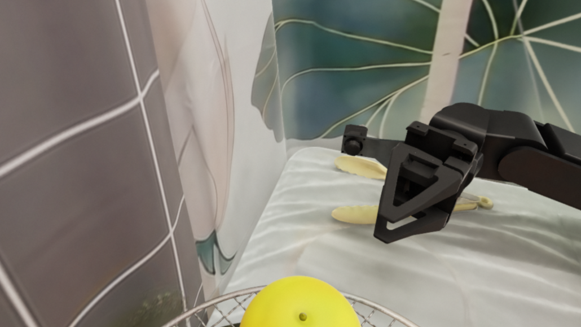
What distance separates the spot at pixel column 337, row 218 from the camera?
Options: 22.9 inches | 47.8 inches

22.9 inches

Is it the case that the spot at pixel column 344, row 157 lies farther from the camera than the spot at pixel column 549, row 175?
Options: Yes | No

Yes

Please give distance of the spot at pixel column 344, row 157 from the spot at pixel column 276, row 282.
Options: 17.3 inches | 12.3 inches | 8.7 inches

17.3 inches

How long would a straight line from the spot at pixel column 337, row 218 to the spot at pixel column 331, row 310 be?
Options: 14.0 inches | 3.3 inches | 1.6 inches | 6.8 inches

14.0 inches

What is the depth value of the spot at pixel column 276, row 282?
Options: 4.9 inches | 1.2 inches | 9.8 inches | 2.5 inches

9.8 inches

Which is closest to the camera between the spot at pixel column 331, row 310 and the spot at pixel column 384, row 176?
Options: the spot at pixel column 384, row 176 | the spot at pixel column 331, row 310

the spot at pixel column 331, row 310

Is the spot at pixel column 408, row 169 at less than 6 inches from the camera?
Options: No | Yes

No

